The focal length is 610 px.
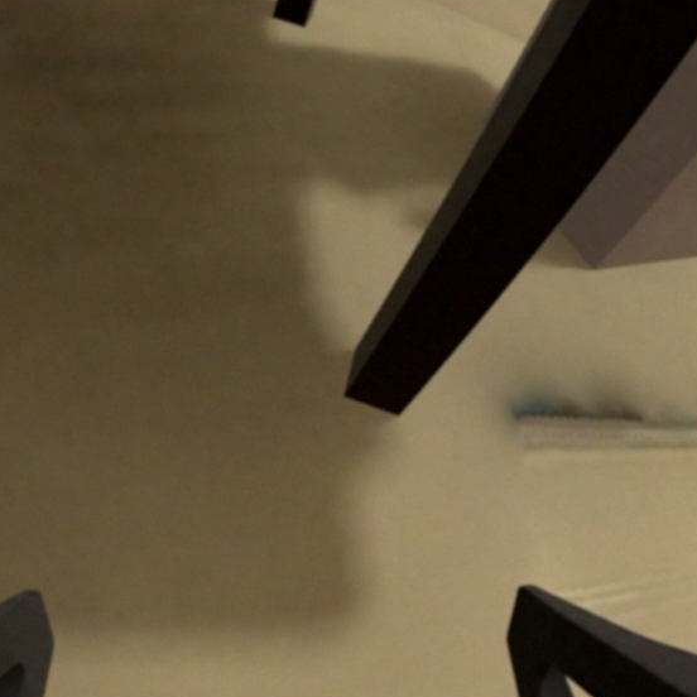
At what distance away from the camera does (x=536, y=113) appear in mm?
323

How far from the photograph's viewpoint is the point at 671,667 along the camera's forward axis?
0.063m

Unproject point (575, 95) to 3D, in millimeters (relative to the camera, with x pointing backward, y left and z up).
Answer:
(-308, -128, 141)

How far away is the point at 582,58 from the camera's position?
28.9 cm

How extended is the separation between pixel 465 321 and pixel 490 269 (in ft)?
0.200

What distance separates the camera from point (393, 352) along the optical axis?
0.528 metres

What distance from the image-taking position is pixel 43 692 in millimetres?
90

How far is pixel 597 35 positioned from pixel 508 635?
0.962 ft

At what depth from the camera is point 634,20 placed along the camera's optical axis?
0.264 m

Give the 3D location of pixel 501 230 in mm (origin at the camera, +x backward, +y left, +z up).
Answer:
(-398, -103, 79)

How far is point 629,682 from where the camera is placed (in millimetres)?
67

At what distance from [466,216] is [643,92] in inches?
5.64

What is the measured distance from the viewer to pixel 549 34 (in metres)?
0.314

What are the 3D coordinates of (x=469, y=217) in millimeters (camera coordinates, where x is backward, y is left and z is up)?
(-396, -80, 86)

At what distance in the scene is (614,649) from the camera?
0.072 metres
